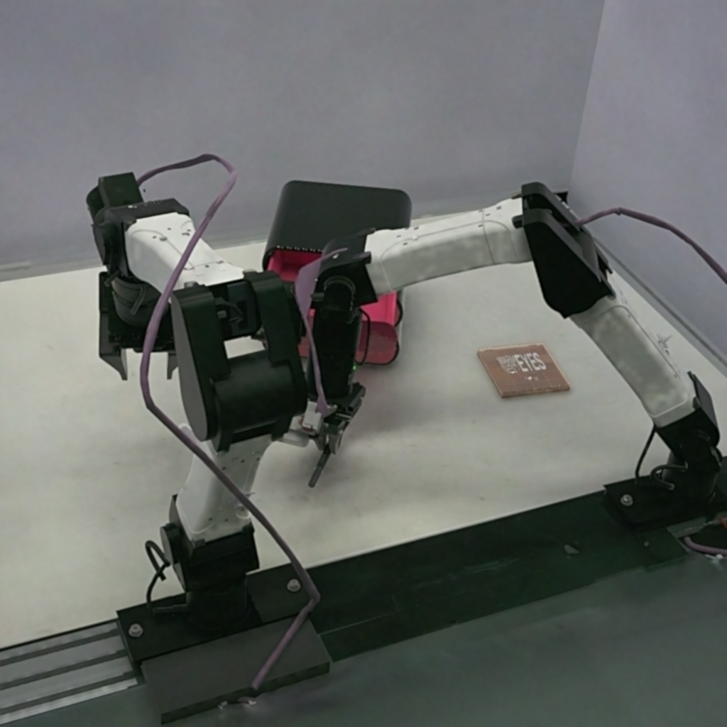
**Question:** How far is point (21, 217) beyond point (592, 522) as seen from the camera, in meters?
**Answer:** Roughly 0.33 meters

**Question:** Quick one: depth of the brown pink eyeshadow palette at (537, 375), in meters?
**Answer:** Roughly 1.61 meters

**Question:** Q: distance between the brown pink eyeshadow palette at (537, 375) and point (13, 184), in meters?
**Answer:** Roughly 0.82 meters

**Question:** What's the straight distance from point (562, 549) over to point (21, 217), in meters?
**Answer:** Roughly 0.95 meters

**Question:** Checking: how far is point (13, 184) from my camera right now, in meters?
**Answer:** Roughly 1.69 meters

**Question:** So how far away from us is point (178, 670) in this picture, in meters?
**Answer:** Roughly 1.15 meters

